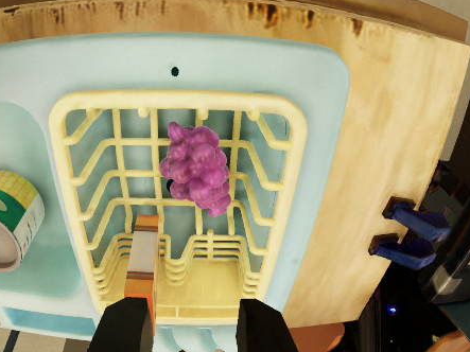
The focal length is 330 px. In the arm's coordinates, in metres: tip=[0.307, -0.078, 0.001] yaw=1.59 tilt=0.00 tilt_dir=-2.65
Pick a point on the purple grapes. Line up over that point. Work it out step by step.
Purple grapes: pixel (199, 183)
Going straight down, the gripper lands at: (194, 176)
Error right in the image ~ 0.003 m
Error up in the image ~ -0.002 m
Image right, in the arm's axes = (cos(yaw), sin(yaw)) = (cos(1.59), sin(1.59)) = (-0.019, 1.000)
Image up, in the arm's axes = (-sin(yaw), cos(yaw)) = (-1.000, -0.019)
Move = error right * image right + error up * image up = 0.003 * (-0.019, 1.000) + (-0.002) * (-1.000, -0.019) = (0.002, 0.003) m
Target = tip + move = (0.307, -0.078) + (0.002, 0.003) = (0.309, -0.075) m
Distance to move = sqrt(0.002**2 + 0.003**2) = 0.004 m
Already lined up (within 0.02 m)? 0.004 < 0.02, so yes
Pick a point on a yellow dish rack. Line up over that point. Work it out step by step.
Yellow dish rack: pixel (221, 294)
Going straight down, the gripper lands at: (194, 176)
Error right in the image ~ 0.020 m
Error up in the image ~ -0.098 m
Image right, in the arm's axes = (cos(yaw), sin(yaw)) = (cos(1.59), sin(1.59)) = (-0.019, 1.000)
Image up, in the arm's axes = (-sin(yaw), cos(yaw)) = (-1.000, -0.019)
Move = error right * image right + error up * image up = 0.020 * (-0.019, 1.000) + (-0.098) * (-1.000, -0.019) = (0.098, 0.022) m
Target = tip + move = (0.307, -0.078) + (0.098, 0.022) = (0.405, -0.056) m
Distance to move = sqrt(0.098**2 + 0.022**2) = 0.100 m
Already lined up (within 0.02 m)? 0.100 >= 0.02, so no
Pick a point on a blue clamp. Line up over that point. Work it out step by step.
Blue clamp: pixel (396, 252)
Going straight down, the gripper lands at: (194, 176)
Error right in the image ~ 0.214 m
Error up in the image ~ -0.121 m
Image right, in the arm's axes = (cos(yaw), sin(yaw)) = (cos(1.59), sin(1.59)) = (-0.019, 1.000)
Image up, in the arm's axes = (-sin(yaw), cos(yaw)) = (-1.000, -0.019)
Move = error right * image right + error up * image up = 0.214 * (-0.019, 1.000) + (-0.121) * (-1.000, -0.019) = (0.117, 0.216) m
Target = tip + move = (0.307, -0.078) + (0.117, 0.216) = (0.424, 0.138) m
Distance to move = sqrt(0.117**2 + 0.216**2) = 0.246 m
Already lined up (within 0.02 m)? 0.246 >= 0.02, so no
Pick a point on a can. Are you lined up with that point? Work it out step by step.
Can: pixel (9, 193)
Going straight down, the gripper lands at: (194, 176)
Error right in the image ~ -0.140 m
Error up in the image ~ -0.027 m
Image right, in the arm's axes = (cos(yaw), sin(yaw)) = (cos(1.59), sin(1.59)) = (-0.019, 1.000)
Image up, in the arm's axes = (-sin(yaw), cos(yaw)) = (-1.000, -0.019)
Move = error right * image right + error up * image up = -0.140 * (-0.019, 1.000) + (-0.027) * (-1.000, -0.019) = (0.030, -0.139) m
Target = tip + move = (0.307, -0.078) + (0.030, -0.139) = (0.337, -0.217) m
Distance to move = sqrt(0.030**2 + (-0.139)**2) = 0.142 m
Lined up (within 0.02 m)? 0.142 >= 0.02, so no
